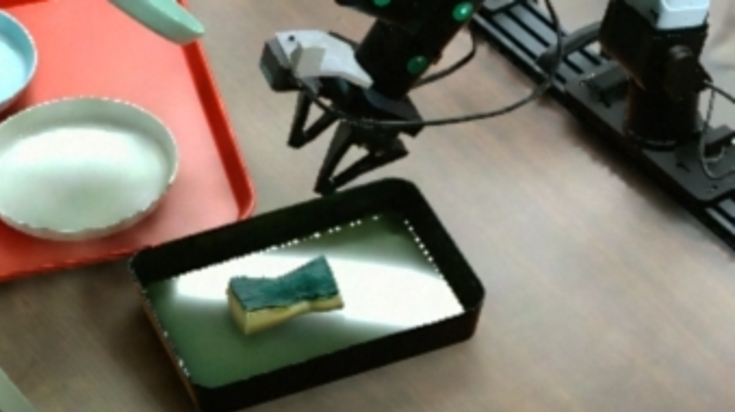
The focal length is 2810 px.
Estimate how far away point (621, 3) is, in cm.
238.5
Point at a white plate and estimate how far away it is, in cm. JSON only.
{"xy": [50, 189], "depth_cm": 254.1}
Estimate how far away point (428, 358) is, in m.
2.361
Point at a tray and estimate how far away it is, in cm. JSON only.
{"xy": [406, 311], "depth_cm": 238.6}
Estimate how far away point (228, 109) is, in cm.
260.4
